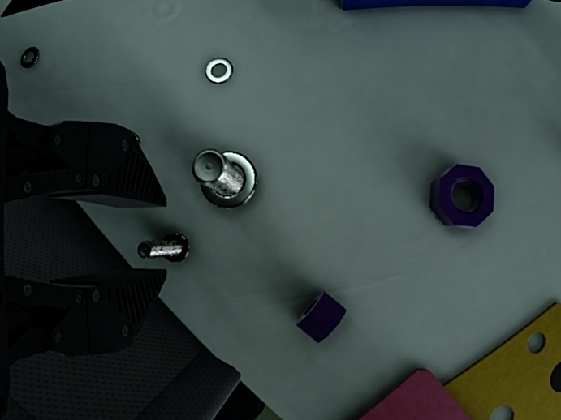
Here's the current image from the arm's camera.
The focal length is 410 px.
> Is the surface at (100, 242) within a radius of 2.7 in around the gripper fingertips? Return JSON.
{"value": false}
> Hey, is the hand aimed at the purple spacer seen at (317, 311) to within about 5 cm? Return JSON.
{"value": false}
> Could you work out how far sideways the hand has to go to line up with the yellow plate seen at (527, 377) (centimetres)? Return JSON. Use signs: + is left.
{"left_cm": -24.7}
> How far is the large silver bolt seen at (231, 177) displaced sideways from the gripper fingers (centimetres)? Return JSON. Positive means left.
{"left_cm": -4.3}
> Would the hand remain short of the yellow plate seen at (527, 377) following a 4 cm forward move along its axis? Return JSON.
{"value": true}
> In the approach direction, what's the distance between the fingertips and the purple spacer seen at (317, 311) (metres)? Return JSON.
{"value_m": 0.046}
